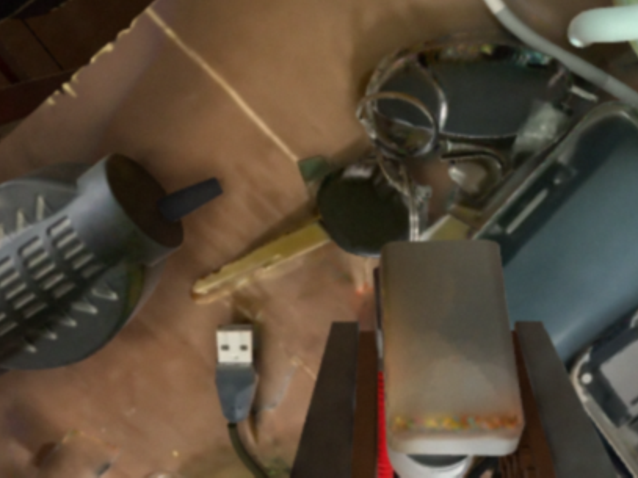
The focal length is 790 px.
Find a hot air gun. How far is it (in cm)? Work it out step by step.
Pixel: (79, 234)
Endpoints: (104, 157), (104, 347)
Size in pixels = 347 - 157 = 190 px
True size: about 5.7 cm
Distance = focal length * true size / size in pixels = 790 * 5.7 / 190 = 23.7 cm
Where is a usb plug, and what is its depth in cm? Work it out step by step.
Pixel: (240, 398)
Endpoints: (214, 373), (258, 373)
Size in pixels = 258 - 214 = 44 px
True size: about 1.5 cm
Distance = focal length * true size / size in pixels = 790 * 1.5 / 44 = 26.9 cm
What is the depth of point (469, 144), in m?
0.251
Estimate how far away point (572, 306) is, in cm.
24.4
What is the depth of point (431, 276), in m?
0.107
